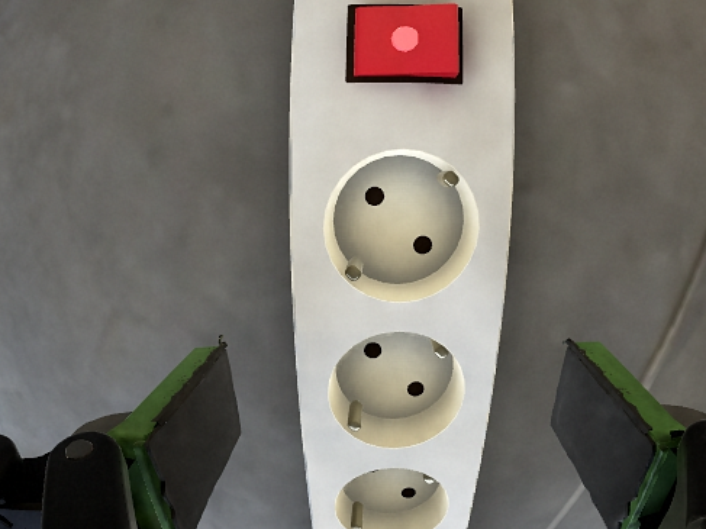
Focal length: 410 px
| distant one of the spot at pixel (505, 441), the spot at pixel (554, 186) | The spot at pixel (505, 441). |
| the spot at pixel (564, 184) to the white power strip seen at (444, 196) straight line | 49 mm. |
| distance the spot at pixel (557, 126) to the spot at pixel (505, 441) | 119 mm. |
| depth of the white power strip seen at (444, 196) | 106 mm. |
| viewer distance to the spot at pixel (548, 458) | 145 mm. |
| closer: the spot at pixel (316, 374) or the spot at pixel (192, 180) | The spot at pixel (316, 374). |
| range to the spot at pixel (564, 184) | 122 mm. |
